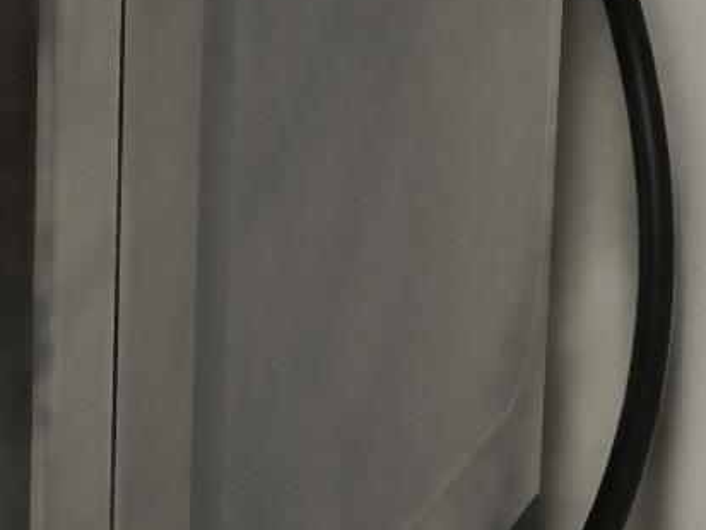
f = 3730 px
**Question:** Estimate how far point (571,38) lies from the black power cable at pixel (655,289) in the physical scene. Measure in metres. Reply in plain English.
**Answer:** I get 0.054m.

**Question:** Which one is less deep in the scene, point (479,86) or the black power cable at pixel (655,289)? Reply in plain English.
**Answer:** Point (479,86), by the look of it.

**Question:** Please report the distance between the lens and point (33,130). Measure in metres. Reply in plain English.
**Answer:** Estimated at 0.380m.

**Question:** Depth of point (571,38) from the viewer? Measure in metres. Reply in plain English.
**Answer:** Depth: 0.692m.

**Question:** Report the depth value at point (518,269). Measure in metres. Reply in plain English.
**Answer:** About 0.624m.

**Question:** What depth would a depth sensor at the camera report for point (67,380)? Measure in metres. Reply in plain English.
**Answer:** 0.391m, roughly.

